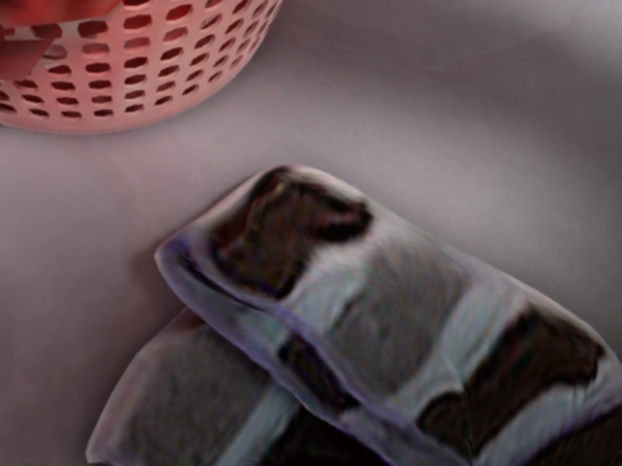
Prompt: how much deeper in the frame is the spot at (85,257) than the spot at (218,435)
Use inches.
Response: 1.7 inches

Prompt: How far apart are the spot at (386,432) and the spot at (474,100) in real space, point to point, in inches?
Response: 7.3 inches

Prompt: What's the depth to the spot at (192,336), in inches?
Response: 10.6 inches

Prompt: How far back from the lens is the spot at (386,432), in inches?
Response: 10.8 inches

